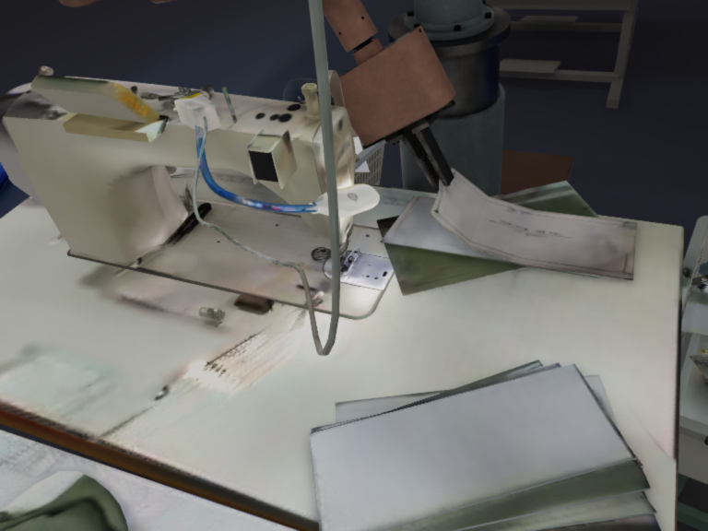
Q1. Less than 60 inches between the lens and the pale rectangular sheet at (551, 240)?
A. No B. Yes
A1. B

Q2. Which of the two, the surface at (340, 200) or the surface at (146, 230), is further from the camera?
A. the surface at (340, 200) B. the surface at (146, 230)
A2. B

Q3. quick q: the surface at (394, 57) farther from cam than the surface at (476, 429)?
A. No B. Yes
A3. B

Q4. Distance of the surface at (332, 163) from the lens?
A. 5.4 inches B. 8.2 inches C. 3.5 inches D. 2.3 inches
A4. B

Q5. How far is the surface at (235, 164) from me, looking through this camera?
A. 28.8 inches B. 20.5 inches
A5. A

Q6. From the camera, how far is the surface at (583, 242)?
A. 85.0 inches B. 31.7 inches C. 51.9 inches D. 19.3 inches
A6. B

